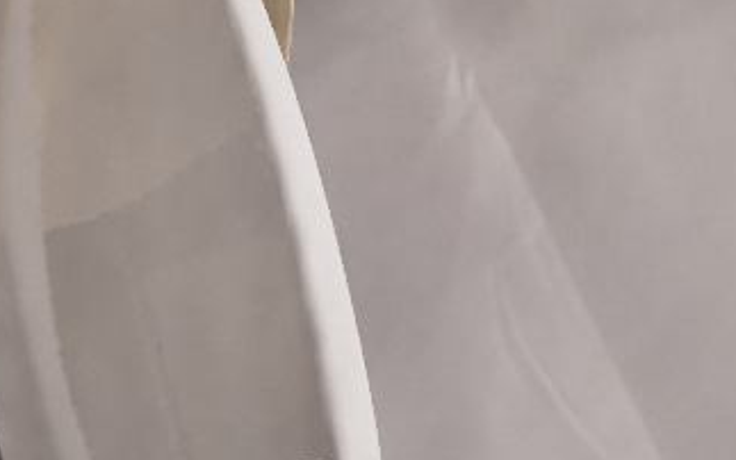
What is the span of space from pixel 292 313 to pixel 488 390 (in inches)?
13.39

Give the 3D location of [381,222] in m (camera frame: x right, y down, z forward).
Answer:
(0.007, -0.004, 0.502)

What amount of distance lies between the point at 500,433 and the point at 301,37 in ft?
0.86

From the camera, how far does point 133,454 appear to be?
219mm

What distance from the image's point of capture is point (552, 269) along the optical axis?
0.46m

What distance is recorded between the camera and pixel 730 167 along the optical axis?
424 mm

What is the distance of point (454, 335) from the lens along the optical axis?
1.563 ft

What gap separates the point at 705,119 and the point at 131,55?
326 millimetres

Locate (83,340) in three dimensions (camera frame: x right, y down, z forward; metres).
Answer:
(-0.079, 0.031, 0.240)

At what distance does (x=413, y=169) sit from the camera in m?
0.49

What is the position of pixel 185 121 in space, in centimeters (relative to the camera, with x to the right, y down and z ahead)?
(-3.5, -2.0, 16.6)

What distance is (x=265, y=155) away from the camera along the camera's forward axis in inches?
5.64

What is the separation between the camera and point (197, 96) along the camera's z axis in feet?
0.53

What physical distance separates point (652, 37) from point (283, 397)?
0.36 m

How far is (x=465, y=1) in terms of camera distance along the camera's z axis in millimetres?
497

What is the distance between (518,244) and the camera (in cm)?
46.5

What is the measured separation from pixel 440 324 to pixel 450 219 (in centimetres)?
5.8

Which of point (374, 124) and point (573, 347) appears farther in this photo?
point (374, 124)

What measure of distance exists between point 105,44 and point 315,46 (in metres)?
0.35
